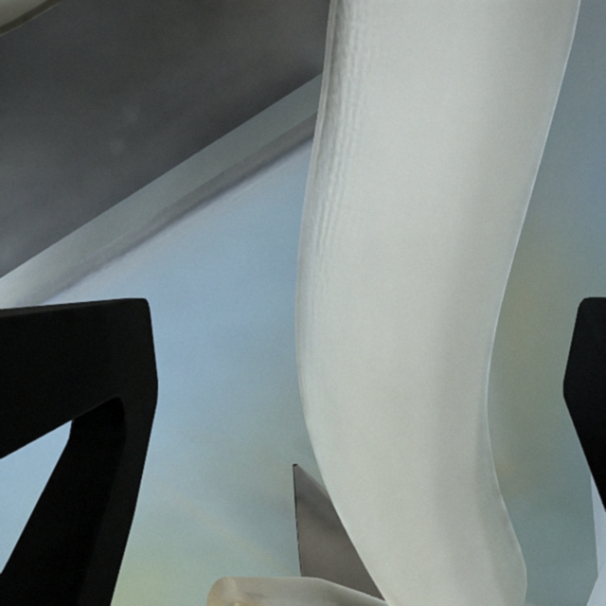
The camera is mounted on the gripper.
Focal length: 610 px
the point at <600, 263> rearward offset from the long white radish at pixel <455, 157> (centimeters):
7.6
depth reading for the point at <231, 243> (centimeters):
14.6
camera range gap the point at <342, 480> over the point at <77, 433> (centimeters):
8.0
the point at <579, 315> camera range (centimeters):
7.7
the point at <483, 61> z-depth (centimeters):
9.1
